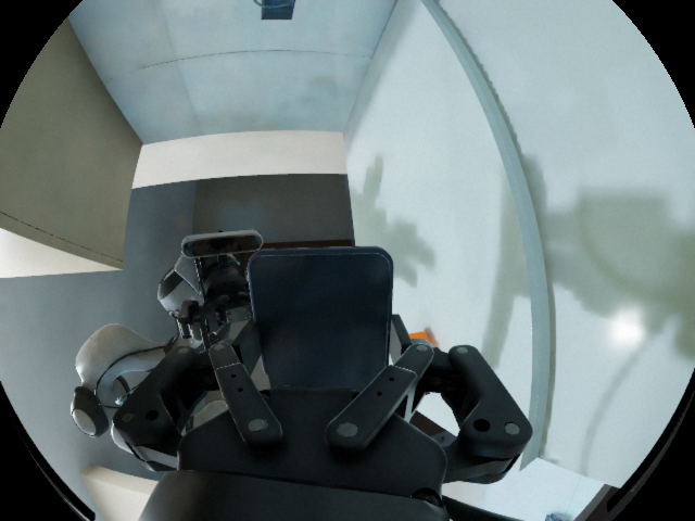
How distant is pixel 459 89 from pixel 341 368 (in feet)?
0.814

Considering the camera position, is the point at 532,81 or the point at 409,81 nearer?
the point at 532,81

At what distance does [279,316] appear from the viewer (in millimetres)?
139

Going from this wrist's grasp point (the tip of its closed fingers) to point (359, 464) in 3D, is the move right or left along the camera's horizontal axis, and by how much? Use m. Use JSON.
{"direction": "right", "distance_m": 0.018}

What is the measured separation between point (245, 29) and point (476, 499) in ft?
7.305

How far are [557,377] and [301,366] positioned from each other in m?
0.186

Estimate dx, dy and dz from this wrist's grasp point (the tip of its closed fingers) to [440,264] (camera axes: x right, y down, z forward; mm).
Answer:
(109, -37, 86)

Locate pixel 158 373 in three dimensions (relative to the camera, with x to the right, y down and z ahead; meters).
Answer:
(-0.079, 0.047, 0.079)

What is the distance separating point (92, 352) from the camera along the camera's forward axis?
1.027 feet

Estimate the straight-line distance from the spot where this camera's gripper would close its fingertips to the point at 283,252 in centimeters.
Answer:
5.8

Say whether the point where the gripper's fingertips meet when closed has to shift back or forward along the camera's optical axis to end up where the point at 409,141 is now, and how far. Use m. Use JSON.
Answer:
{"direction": "forward", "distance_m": 0.122}

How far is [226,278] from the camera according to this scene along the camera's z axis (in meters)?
0.328

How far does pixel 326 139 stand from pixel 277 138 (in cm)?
13.7

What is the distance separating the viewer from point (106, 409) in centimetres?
31.3

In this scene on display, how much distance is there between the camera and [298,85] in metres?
0.413

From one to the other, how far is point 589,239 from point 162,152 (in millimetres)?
871

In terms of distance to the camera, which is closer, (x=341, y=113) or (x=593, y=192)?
(x=593, y=192)

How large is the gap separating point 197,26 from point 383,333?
48.1 centimetres

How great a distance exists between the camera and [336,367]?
0.485 ft

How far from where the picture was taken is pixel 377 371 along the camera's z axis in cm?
14.9

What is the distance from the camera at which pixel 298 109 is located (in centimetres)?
48.4

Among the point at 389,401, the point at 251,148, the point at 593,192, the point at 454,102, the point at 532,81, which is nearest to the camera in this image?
the point at 389,401

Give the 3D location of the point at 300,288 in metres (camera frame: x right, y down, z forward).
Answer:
(-0.025, 0.015, 0.136)

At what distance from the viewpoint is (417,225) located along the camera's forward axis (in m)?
0.289

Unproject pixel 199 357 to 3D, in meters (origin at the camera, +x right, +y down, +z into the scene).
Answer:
(-0.072, 0.047, 0.104)

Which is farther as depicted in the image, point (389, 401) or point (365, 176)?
point (365, 176)

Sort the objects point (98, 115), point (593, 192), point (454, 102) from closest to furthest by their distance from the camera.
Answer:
point (593, 192), point (454, 102), point (98, 115)
